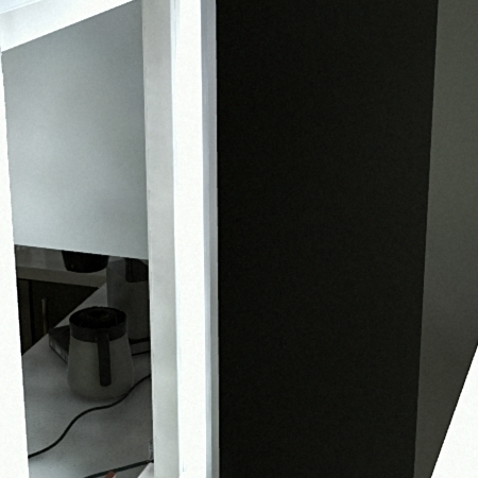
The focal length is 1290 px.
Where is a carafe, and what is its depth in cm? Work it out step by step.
Pixel: (111, 359)
Endpoints: (69, 352), (130, 352)
Apparent span = 130 - 69 = 61 px
True span ≈ 14.0 cm
Distance = focal length · true span / apparent span = 1290 · 14.0 / 61 = 296.1 cm
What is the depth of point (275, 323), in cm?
248.9
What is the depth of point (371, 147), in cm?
318.8
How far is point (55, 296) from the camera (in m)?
3.814
